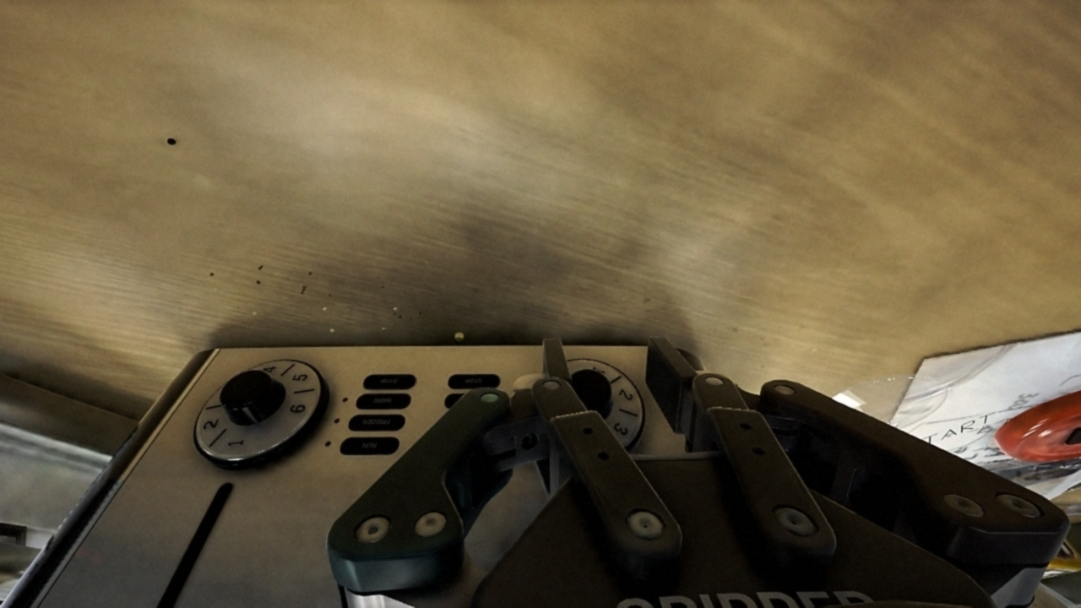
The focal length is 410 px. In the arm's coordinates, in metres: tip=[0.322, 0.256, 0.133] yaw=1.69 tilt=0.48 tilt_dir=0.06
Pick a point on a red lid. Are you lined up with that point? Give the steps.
Red lid: at (1034, 436)
Spot straight below the gripper: (594, 294)
Error right in the image: about 0.313 m
Error up in the image: about -0.120 m
Image right, in the arm's axes = (cos(yaw), sin(yaw)) = (cos(1.69), sin(1.69)) = (-0.119, 0.993)
Image up, in the arm's axes = (-sin(yaw), cos(yaw)) = (-0.993, -0.119)
Move = error right * image right + error up * image up = 0.313 * (-0.119, 0.993) + (-0.120) * (-0.993, -0.119) = (0.082, 0.325) m
Target = tip + move = (0.322, 0.256) + (0.082, 0.325) = (0.404, 0.581) m
Distance to move = sqrt(0.082^2 + 0.325^2) = 0.335 m
Lined up (within 0.02 m)? 0.335 >= 0.02, so no
